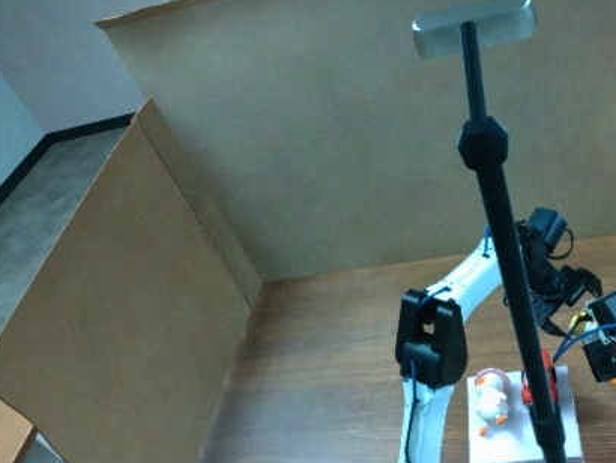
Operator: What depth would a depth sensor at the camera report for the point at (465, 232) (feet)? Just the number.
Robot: 5.1
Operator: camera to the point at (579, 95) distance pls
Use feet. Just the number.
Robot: 4.2
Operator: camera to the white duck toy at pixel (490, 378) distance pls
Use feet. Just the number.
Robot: 3.7
